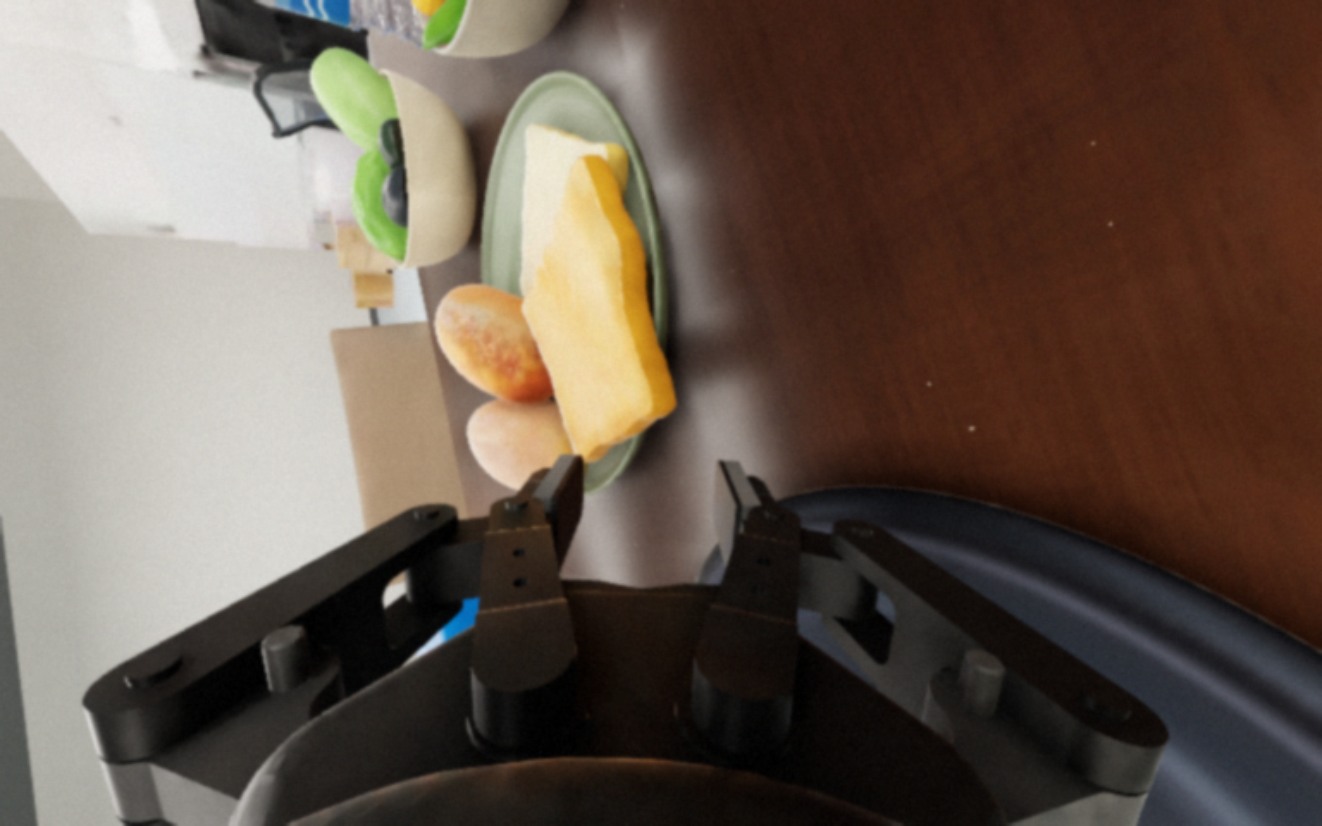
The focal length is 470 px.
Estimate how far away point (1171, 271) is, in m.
0.101
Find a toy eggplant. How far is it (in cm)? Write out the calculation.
Pixel: (396, 190)
Endpoints: (395, 168), (395, 223)
Span in the image = 223 - 168 = 55 px
Physical span ≈ 4.8 cm
Depth = focal length · physical span / span in the image = 470 · 4.8 / 55 = 41.0 cm
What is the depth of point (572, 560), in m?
0.387
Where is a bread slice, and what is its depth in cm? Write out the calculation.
Pixel: (580, 329)
Endpoints: (557, 208), (638, 433)
Span in the image = √((638 - 557)² + (433 - 208)²) = 239 px
Physical span ≈ 12.1 cm
Depth = focal length · physical span / span in the image = 470 · 12.1 / 239 = 23.8 cm
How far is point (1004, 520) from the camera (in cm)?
12.2
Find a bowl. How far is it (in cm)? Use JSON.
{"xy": [432, 135], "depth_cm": 39.5}
